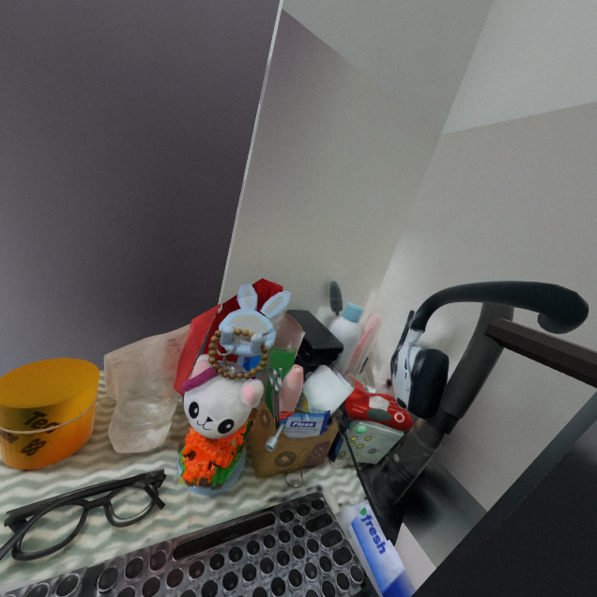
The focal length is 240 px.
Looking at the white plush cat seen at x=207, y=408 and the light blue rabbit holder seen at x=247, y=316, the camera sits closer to the white plush cat.
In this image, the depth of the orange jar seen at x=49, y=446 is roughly 302 millimetres.
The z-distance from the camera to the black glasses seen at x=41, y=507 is 260 millimetres.
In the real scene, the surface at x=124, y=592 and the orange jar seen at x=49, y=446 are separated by 199 millimetres, point to point.
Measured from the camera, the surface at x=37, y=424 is 284 millimetres away.
